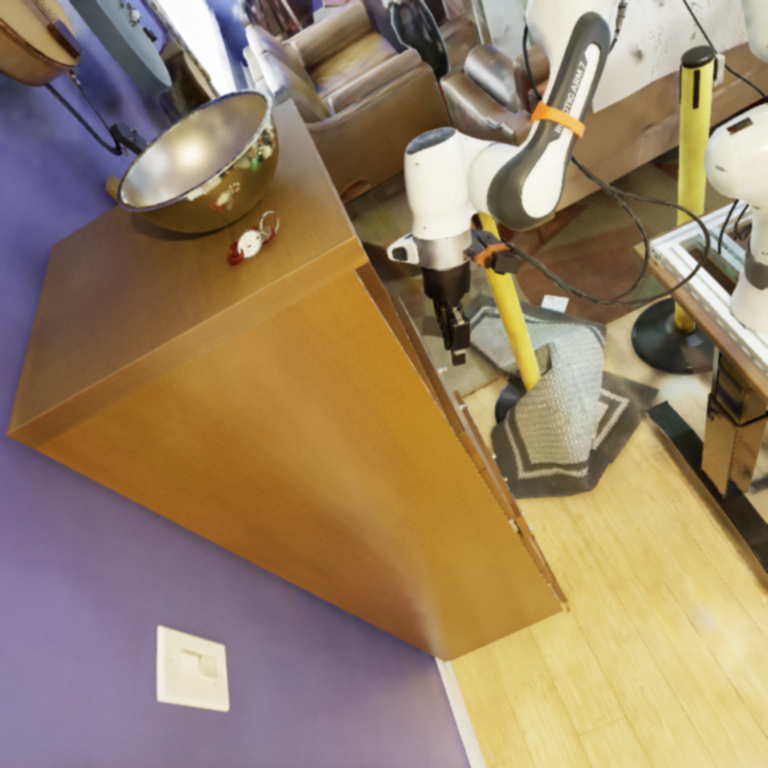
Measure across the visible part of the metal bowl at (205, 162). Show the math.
Physical size ≈ 16.7 cm
Edges: (144, 216), (273, 120)
Apparent size = √((273 - 144)² + (216 - 120)²) = 161 px
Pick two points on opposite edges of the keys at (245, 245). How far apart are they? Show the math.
Physical size ≈ 7.0 cm
Edges: (228, 262), (277, 216)
Apparent size = √((277 - 228)² + (262 - 216)²) = 67 px
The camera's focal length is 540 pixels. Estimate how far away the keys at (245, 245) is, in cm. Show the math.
Distance = focal length · physical size / apparent size = 540 · 7.0 / 67 = 56.4 cm
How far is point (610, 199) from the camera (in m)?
2.434
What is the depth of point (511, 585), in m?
1.313
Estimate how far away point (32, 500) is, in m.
0.555
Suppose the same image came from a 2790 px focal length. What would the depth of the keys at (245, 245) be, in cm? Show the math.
Distance = focal length · physical size / apparent size = 2790 · 7.0 / 67 = 291.5 cm
